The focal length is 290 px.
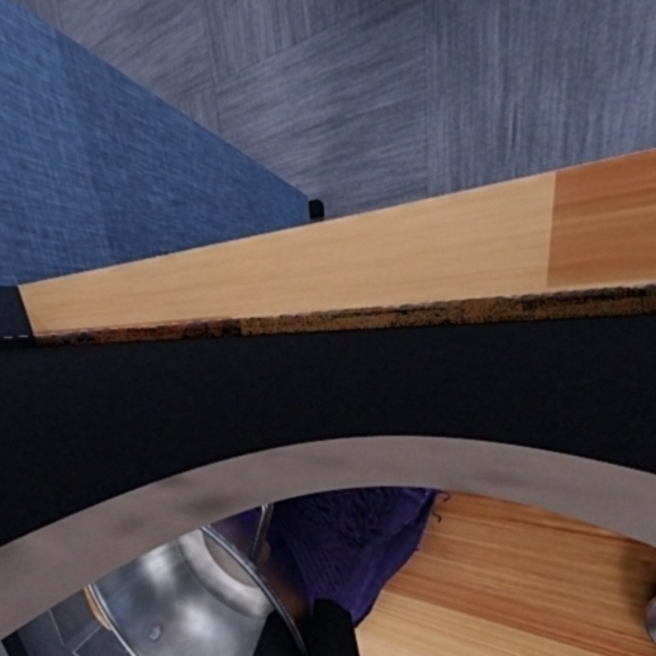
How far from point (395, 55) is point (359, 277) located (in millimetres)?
761

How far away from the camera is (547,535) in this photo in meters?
0.078

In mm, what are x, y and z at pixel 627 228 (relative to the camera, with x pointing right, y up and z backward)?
(73, 21, -72)

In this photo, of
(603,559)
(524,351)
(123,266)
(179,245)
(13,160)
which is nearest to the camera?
(524,351)

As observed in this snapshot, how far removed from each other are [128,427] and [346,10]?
3.010 feet

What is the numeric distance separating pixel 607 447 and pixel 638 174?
0.092m

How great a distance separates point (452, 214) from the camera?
0.089 m

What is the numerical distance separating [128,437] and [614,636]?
0.499ft

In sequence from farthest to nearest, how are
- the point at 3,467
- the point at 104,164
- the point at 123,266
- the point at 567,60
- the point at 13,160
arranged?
the point at 567,60, the point at 104,164, the point at 13,160, the point at 123,266, the point at 3,467

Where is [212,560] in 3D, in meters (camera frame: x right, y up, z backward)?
(-0.051, -0.107, -0.112)

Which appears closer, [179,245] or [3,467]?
[3,467]

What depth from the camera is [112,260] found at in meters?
0.328

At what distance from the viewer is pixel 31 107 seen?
296mm

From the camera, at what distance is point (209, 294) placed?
0.428 ft

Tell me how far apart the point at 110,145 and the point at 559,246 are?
416 mm

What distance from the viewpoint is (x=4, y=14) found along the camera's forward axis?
29.4cm

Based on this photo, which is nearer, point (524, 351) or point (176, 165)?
point (524, 351)

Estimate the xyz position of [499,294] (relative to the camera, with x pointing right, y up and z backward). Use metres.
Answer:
(0.050, 0.007, -0.084)

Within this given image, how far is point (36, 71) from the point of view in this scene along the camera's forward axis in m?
0.305

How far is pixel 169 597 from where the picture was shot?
0.107 m

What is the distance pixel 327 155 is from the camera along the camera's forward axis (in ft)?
2.451

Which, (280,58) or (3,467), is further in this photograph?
(280,58)

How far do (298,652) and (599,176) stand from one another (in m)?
0.140
